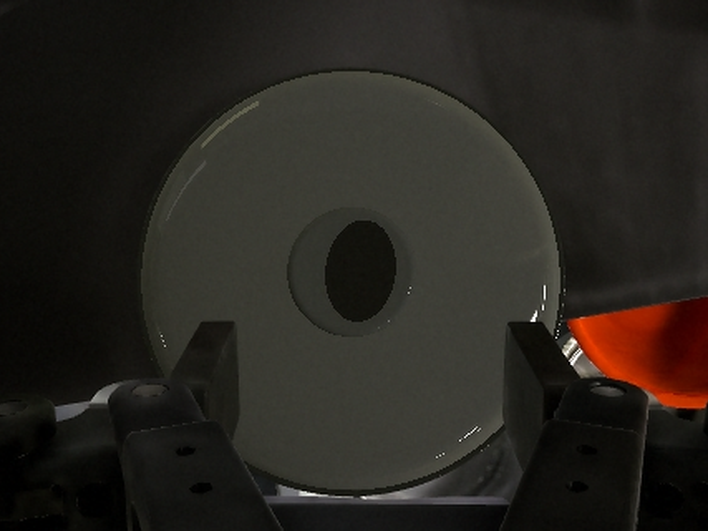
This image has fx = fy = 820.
[request] I need to know which of point (241, 493) and point (703, 399) is farther from the camera.
[reply] point (703, 399)
[request] Compute the depth of point (196, 500) in camera coordinates. [centimetres] Leave out the unit.
[reply] 8.1
[request] Which one is farther, camera-wise: point (158, 447) or point (516, 332)?
[reply] point (516, 332)
[request] Along the viewing direction, how far away is point (615, 438) (centimetres)? Leave out the unit.
[reply] 9.5
[request] Is point (554, 470) nearer than 4.7 cm to the camera or not? Yes or no?
[reply] No.
